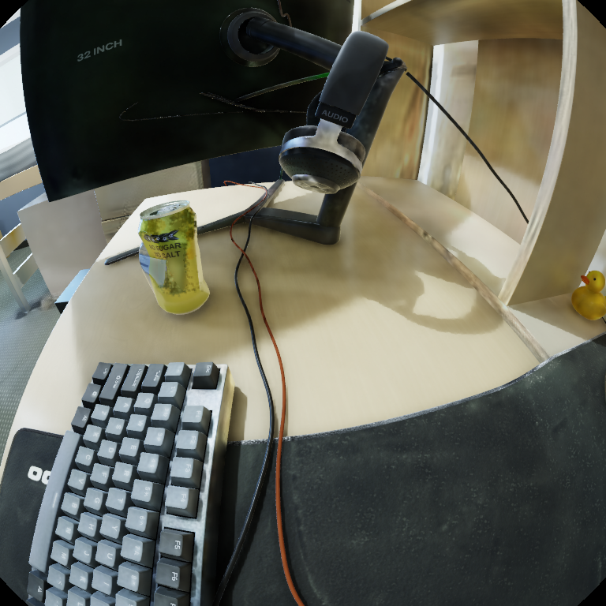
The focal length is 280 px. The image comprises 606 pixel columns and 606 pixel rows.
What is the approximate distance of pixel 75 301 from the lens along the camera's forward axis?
312 mm

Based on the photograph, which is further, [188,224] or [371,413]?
[188,224]

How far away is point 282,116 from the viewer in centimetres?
45.2

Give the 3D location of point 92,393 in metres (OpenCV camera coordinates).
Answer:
(-0.171, 0.073, 0.176)

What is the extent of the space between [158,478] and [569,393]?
1.182 ft

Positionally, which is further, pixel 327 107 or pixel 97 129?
pixel 97 129

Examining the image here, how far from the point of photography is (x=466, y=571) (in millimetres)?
100

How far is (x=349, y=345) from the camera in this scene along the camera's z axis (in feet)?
0.881

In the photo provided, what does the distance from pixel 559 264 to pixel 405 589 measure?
40.5 cm

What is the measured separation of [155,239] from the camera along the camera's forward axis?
0.770ft

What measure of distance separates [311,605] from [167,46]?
0.587 m

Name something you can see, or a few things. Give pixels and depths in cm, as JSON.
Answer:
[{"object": "red mouse cable", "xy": [283, 554], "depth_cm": 11.9}, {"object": "black headphones", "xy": [324, 162], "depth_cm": 27.1}, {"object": "yellow can", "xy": [160, 246], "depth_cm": 24.1}, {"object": "black cable", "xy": [271, 418], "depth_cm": 19.9}]

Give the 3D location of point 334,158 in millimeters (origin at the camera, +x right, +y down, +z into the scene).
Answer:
(33, -151, 267)

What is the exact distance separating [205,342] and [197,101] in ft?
1.173

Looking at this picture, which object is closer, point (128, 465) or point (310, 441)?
point (128, 465)

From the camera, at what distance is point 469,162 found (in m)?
0.552

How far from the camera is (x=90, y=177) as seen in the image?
326mm

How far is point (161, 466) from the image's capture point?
0.137 meters
